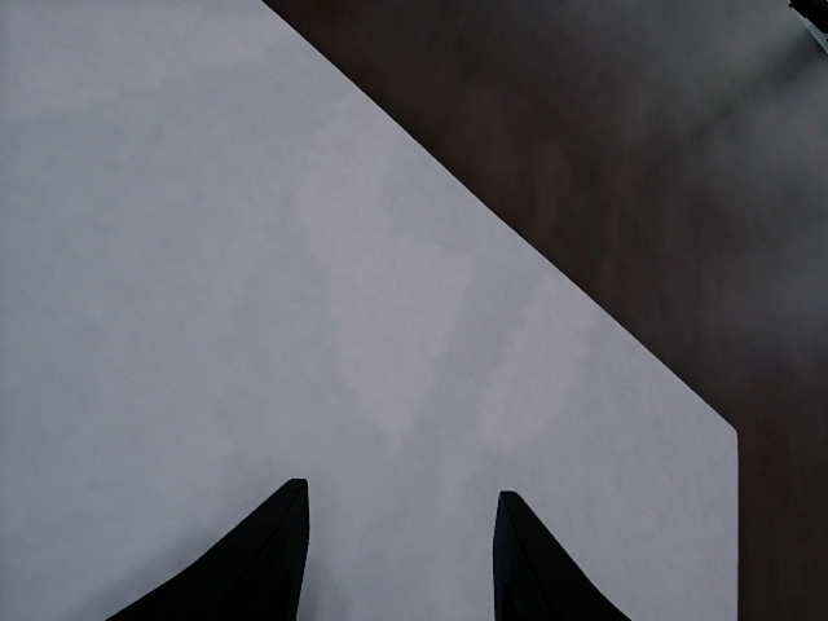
Which side would I find pixel [474, 599] on relative to my fingers, left or right?
Answer:
right
Would pixel [474, 599] remain out ahead of the end effector after it moves 1.6 centimetres forward?
Answer:
yes
Q: fingertip offset to pixel [73, 120] in gripper frame, in centimeters? Round it.
Answer:
left: 8; up: 6; forward: 6
Compared with the jaws, is pixel [384, 4] on the left or the right?
Answer:
left
Along the gripper's forward direction, how far do the fingertips have left to pixel [384, 4], in centimeters? Round it. Leave out the unit.
Answer:
18
